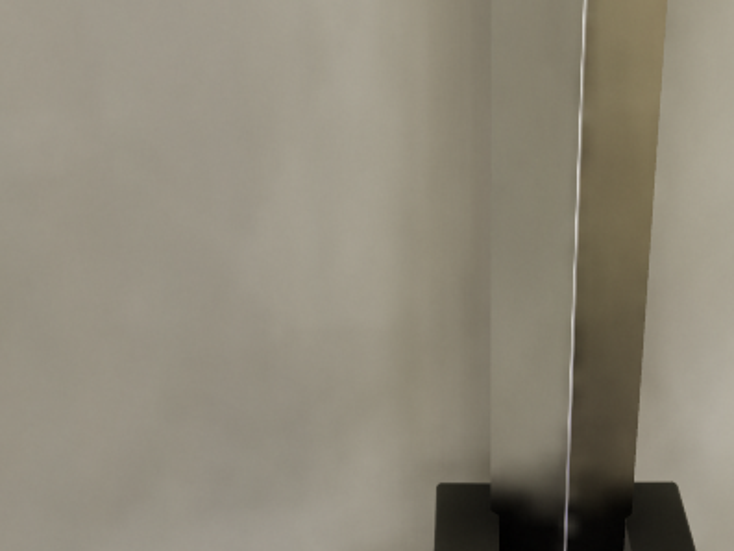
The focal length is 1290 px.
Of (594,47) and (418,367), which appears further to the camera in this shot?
(418,367)

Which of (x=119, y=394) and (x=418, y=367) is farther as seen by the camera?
(x=418, y=367)

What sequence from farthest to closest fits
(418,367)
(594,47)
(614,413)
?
(418,367)
(614,413)
(594,47)

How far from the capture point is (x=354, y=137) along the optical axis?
0.467 ft

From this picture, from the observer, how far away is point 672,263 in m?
0.19

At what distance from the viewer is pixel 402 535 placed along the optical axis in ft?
0.56

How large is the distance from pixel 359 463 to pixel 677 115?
0.07 m

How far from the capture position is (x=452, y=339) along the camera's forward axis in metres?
0.17

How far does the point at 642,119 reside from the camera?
12.2cm

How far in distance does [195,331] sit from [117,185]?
2.0cm

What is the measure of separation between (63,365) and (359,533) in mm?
53

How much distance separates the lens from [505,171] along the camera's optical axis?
0.13m

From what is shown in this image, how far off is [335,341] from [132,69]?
0.04 meters

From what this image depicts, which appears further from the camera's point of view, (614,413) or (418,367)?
(418,367)

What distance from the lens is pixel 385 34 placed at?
0.14m

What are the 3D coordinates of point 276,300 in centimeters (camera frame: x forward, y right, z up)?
(14.3, -1.0, -0.3)

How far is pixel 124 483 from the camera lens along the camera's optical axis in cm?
13.8

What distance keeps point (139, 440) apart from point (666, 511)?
0.06 m

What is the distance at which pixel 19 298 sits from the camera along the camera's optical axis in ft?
0.40

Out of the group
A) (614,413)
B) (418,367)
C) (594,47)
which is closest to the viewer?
(594,47)

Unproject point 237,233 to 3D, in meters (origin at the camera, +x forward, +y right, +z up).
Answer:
(0.137, -0.013, 0.004)

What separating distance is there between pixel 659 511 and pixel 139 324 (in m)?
0.06

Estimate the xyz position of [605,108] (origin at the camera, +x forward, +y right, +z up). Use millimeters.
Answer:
(118, 22, 15)
